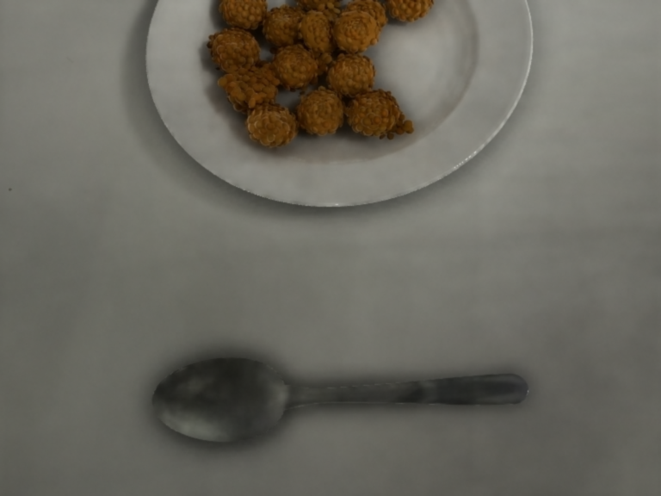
[request] Give the depth of the silver spoon located at column 191, row 399 relative to the camera. Report lengths in centimeters.
[reply] roughly 20.5 centimetres
[request] What distance is the spot at pixel column 101, row 127 from the camera at in centimeters?
[reply] roughly 26.4 centimetres
[request] distance from camera to the spot at pixel column 195, row 195 in centimeters?
[reply] roughly 24.8 centimetres
[request] Tell me the distance from the viewpoint to the spot at pixel column 380, row 132. Report lengths in centimeters.
[reply] roughly 23.8 centimetres
